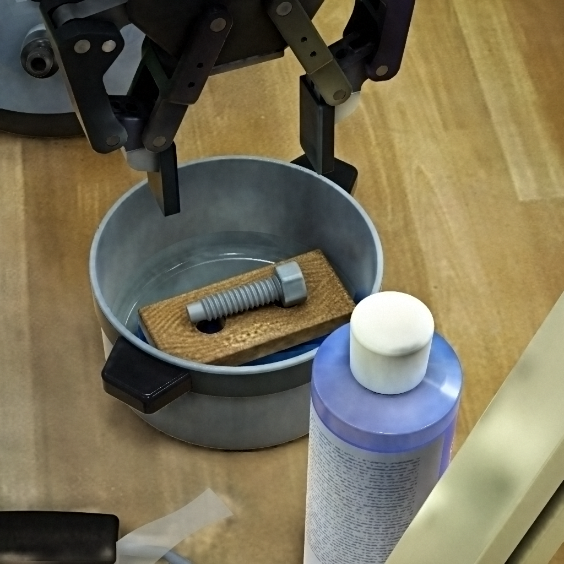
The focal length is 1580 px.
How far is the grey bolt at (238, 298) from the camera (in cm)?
69.2
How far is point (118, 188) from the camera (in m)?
0.783
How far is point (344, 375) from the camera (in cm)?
53.0
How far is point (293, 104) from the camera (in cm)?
82.5
